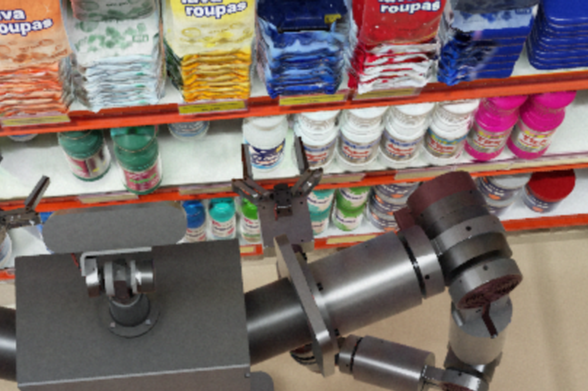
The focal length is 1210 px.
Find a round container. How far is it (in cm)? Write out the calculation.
Location: (351, 215)
Edge pixels: (332, 213), (362, 216)
Size in the image = sqrt((362 - 332)**2 + (216 - 213)**2) = 30 px
Real size ~ 6.6 cm
Depth = focal length * real size / size in the image = 1210 * 6.6 / 30 = 266.2 cm
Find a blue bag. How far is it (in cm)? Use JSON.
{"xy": [275, 54], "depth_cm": 177.8}
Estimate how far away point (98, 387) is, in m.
1.450
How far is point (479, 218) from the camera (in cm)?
152.6
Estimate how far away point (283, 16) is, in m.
1.767
